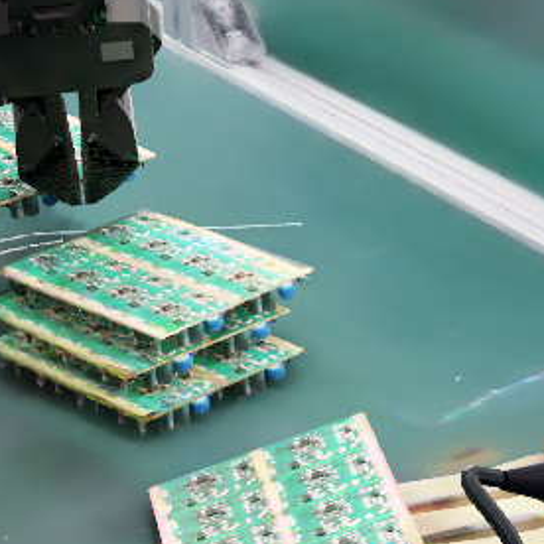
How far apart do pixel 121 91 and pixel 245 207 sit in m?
0.223

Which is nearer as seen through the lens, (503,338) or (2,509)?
(2,509)

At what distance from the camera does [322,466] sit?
1114 mm

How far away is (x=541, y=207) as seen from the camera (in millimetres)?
1409

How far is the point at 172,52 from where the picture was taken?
1697 millimetres

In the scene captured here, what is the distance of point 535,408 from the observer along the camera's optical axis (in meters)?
1.211

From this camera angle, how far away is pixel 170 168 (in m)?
1.512

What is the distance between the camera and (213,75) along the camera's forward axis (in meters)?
1.651

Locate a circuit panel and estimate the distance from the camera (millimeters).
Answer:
[135,259], 1288 millimeters

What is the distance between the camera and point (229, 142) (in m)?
1.543

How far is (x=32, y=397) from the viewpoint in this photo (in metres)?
1.254

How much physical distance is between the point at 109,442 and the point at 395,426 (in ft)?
0.422

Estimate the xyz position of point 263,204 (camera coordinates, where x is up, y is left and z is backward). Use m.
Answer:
(0.037, 0.005, -1.455)

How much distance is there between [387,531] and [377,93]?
589 mm

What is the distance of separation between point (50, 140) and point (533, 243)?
26.9cm

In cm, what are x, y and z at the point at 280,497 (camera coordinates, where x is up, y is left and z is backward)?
(-9.3, -0.4, -110.1)
